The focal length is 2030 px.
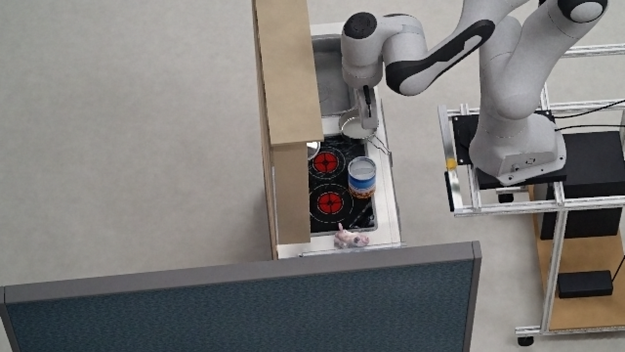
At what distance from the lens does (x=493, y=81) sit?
439.8 cm

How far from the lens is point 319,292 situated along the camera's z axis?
438.8cm

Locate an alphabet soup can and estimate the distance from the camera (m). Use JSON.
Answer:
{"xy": [357, 172], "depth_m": 4.665}

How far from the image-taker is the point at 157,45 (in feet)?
19.111

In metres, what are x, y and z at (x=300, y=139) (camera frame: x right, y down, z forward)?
(-0.026, -0.077, 4.285)

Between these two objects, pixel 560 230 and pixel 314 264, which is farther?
pixel 560 230

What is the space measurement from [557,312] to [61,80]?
157.7 centimetres

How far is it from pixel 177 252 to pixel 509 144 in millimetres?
1190

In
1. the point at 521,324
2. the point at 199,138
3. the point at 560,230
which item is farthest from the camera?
the point at 199,138

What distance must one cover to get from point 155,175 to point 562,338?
1201mm

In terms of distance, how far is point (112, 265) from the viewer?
5421 millimetres

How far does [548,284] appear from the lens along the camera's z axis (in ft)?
16.394

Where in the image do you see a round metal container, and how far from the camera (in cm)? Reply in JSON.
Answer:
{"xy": [348, 122], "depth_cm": 482.8}

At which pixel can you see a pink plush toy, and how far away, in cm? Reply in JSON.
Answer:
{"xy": [353, 240], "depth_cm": 461.8}

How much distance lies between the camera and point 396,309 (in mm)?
4499

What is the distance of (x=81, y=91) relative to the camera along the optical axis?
5.740 m

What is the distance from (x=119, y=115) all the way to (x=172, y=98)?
157 mm

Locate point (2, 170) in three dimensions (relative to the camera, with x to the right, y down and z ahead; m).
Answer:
(-0.855, -0.015, 5.596)

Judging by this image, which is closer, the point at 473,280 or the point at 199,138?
the point at 473,280

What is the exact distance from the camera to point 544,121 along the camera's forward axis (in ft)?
15.380
